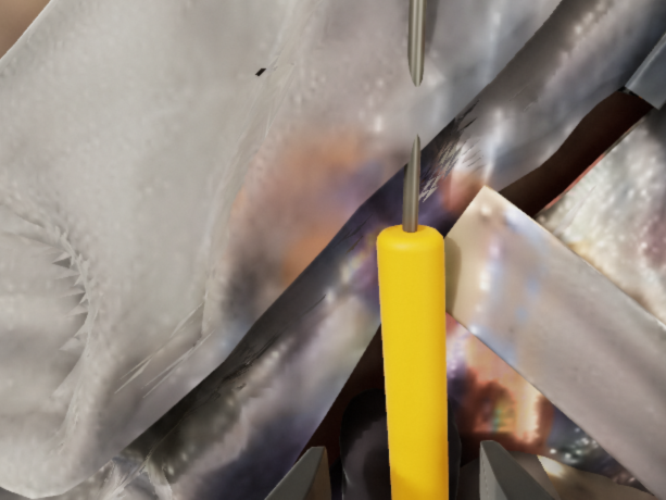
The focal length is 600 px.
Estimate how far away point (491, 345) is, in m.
0.104
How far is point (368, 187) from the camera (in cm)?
9.4
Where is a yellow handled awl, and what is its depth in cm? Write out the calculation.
Location: (422, 426)
Edges: (381, 318), (445, 316)
Size in pixels = √((445 − 381)² + (318 − 316)²) = 64 px
True size ≈ 1.1 cm
Distance from the camera = focal length × true size ÷ size in pixels = 600 × 1.1 ÷ 64 = 10.3 cm
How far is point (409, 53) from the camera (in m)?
0.090
